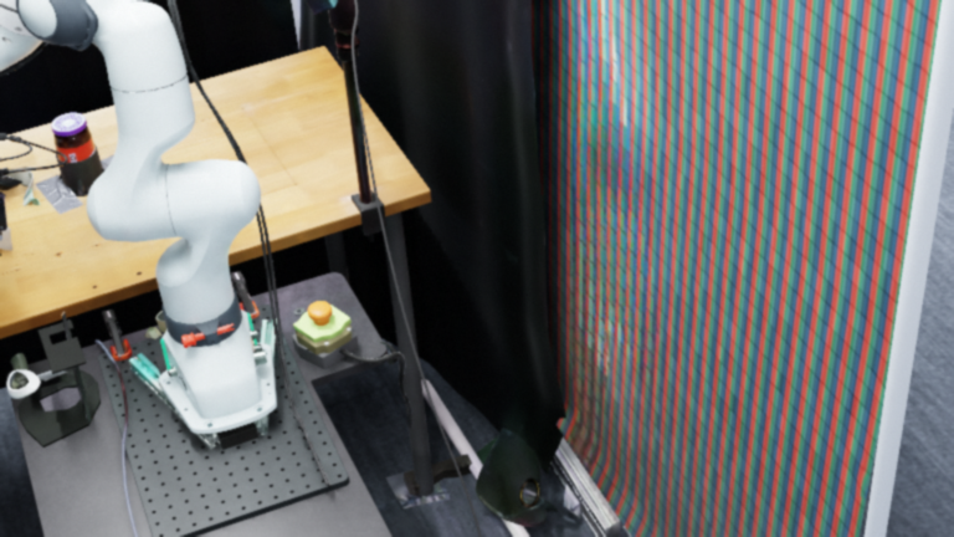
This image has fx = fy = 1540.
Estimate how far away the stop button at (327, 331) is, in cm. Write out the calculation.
True size ≈ 10.5 cm
Opposite edges: (301, 358), (345, 314)
Size in the image = √((345 - 301)² + (358 - 314)²) = 62 px
Depth = focal length · true size / size in the image = 1540 · 10.5 / 62 = 260.8 cm
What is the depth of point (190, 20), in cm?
346.9
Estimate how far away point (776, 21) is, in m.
2.068
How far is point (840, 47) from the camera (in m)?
1.943
